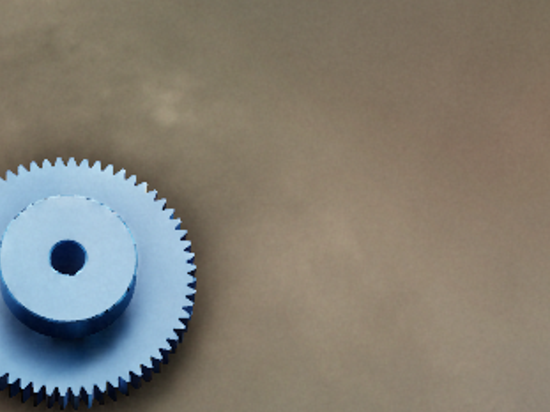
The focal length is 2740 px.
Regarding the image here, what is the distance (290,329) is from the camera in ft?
2.21

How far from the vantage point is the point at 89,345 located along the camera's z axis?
658 mm

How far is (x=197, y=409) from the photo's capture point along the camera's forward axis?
2.180 ft

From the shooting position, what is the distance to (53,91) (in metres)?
0.70

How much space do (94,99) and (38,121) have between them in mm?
16

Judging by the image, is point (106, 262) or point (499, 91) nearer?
point (106, 262)

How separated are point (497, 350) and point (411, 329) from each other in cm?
2.2

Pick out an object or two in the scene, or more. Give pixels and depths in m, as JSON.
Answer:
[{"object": "large blue gear", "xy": [121, 342], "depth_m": 0.659}]

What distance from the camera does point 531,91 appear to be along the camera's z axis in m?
0.71

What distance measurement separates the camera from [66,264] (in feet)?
2.20

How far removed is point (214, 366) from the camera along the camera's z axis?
0.67 metres

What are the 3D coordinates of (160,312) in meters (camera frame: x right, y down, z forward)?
(-0.028, 0.026, 0.663)

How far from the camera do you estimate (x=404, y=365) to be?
673 mm

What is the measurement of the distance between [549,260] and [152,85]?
0.361ft

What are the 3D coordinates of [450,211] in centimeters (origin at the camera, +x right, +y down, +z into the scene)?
(4.4, 0.1, 69.1)

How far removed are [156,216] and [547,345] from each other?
102 millimetres

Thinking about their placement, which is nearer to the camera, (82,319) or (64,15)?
(82,319)
